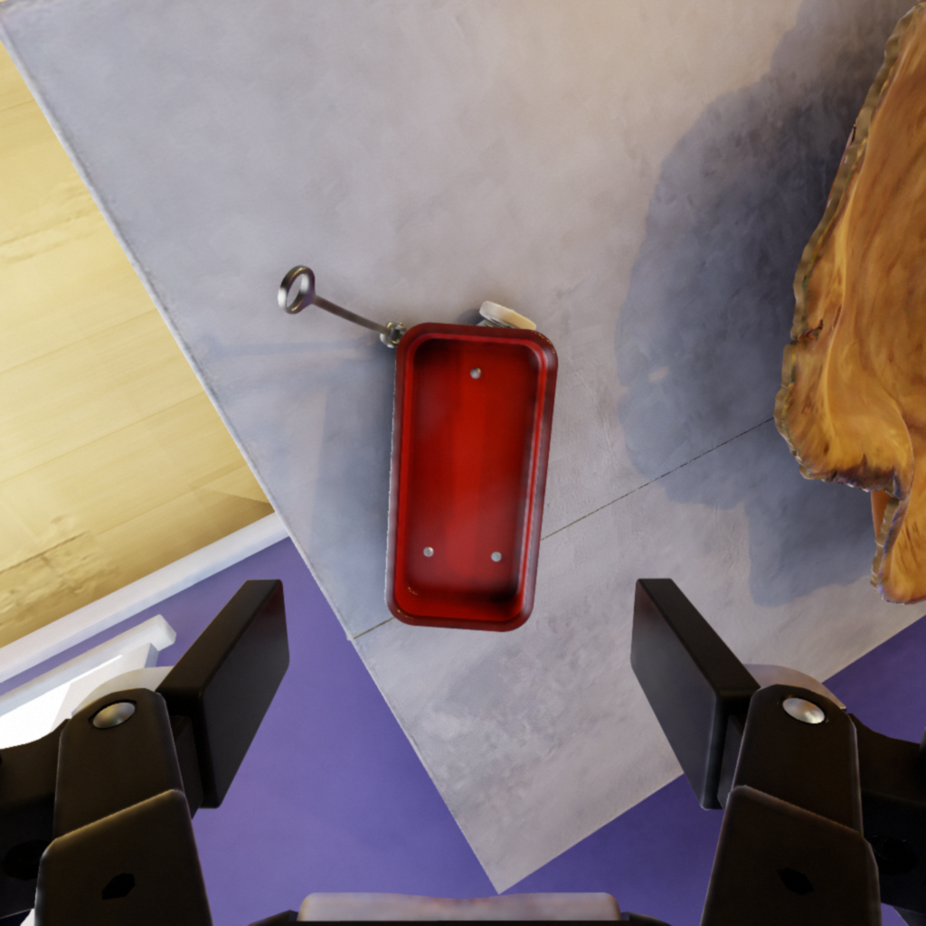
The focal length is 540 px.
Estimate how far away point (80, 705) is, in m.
0.08
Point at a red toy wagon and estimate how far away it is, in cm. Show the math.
Location: (444, 562)
Endpoints: (389, 611), (418, 323)
Span in pixels = sqrt((418 - 389)**2 + (611 - 323)**2) = 289 px
Actual span ~ 9.5 cm
Distance = focal length * actual span / span in pixels = 540 * 9.5 / 289 = 17.8 cm
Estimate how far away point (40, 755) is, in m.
0.07
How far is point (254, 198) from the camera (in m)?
0.16
